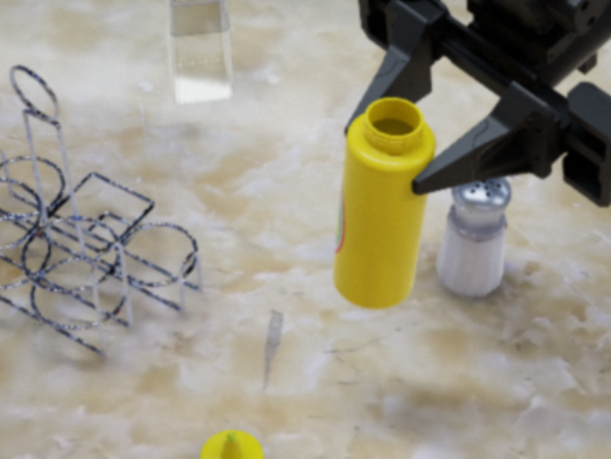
Would a 0.11m slot accommodate the yellow mustard squeeze bottle at (387,225) widthwise?
[a] No
[b] Yes
b
What depth would a depth sensor at the camera report for the yellow mustard squeeze bottle at (387,225)?
[a] 0.764m
[b] 0.359m
[c] 1.627m
[d] 0.168m
a
Along the viewing direction, how far away is the silver wire rack?
[a] 0.916m
[b] 0.605m
a
